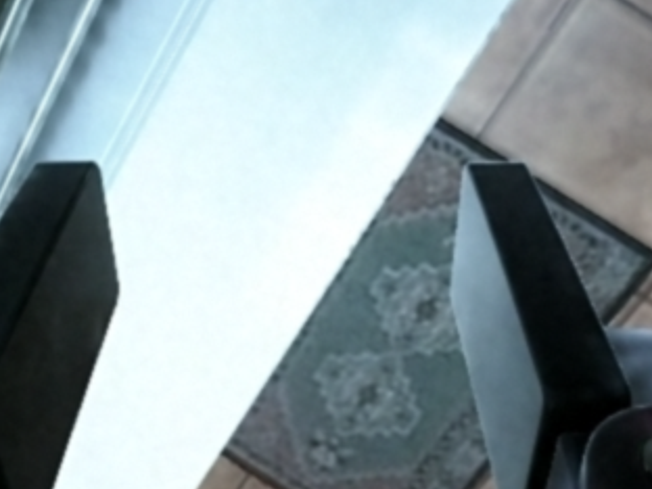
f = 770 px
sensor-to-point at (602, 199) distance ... 123.1 centimeters.
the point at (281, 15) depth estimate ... 27.4 centimeters.
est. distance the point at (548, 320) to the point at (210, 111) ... 24.4 centimeters.
